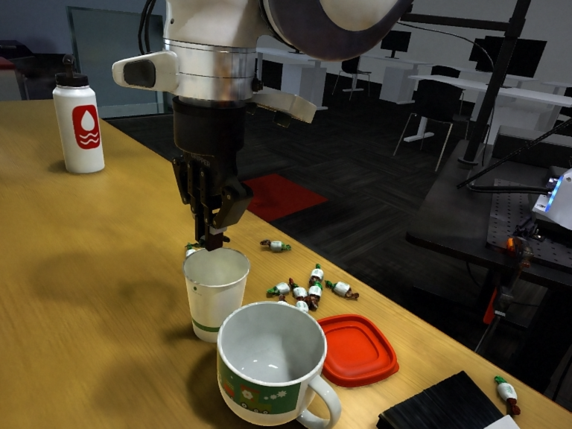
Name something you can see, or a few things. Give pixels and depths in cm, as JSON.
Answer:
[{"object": "white water bottle", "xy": [88, 148], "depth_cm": 91.6}, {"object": "candy", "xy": [505, 389], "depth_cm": 46.0}, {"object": "white mug", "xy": [250, 343], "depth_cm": 46.4}, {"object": "red lid", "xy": [345, 337], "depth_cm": 52.0}]

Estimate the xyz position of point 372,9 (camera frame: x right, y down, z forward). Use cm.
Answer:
(6.1, -14.3, 25.3)

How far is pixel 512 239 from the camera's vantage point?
69.3cm

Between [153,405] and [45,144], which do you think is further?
[45,144]

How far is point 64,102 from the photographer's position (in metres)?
0.85

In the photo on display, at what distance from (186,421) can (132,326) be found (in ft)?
0.55

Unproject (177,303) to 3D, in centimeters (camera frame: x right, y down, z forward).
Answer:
(-16.6, 13.6, 55.4)

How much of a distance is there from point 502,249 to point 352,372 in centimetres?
41.2

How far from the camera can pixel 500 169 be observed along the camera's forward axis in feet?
3.88

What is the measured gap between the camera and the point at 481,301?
160.3 centimetres

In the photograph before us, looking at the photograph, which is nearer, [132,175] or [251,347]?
[251,347]

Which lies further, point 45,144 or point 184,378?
point 45,144

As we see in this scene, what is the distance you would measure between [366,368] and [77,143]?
843mm

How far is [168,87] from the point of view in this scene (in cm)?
33.5

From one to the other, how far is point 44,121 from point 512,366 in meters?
1.61

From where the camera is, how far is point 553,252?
683mm

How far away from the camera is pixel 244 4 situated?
315mm

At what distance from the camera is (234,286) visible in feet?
1.47
